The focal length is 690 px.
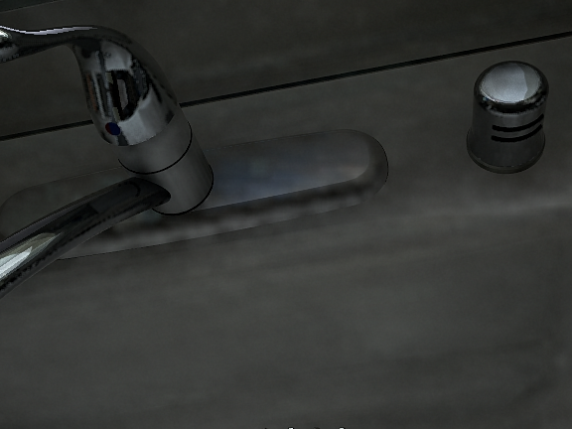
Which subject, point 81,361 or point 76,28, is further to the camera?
point 81,361

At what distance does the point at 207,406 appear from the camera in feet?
1.768

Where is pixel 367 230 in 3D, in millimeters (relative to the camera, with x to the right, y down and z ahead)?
(49, 10, 405)

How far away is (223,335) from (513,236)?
0.200 m

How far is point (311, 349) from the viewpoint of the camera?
0.488m

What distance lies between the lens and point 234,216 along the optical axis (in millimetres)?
416

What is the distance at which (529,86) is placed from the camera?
370mm

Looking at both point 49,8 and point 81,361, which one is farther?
point 81,361

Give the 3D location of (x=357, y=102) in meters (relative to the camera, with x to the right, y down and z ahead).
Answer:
(0.047, -0.074, 0.451)

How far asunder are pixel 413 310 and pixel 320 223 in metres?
0.096

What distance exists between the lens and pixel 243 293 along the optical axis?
426 mm

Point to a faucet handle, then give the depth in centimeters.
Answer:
[133,114], 34.2 centimeters

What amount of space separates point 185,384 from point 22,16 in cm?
28.4

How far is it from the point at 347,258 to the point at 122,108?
0.516ft

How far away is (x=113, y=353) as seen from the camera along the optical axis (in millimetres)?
475

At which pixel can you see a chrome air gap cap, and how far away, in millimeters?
(511, 122), 372 millimeters

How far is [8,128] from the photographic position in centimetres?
51.7

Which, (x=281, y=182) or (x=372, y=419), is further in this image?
(x=372, y=419)

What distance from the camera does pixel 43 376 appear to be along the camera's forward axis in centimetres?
49.5
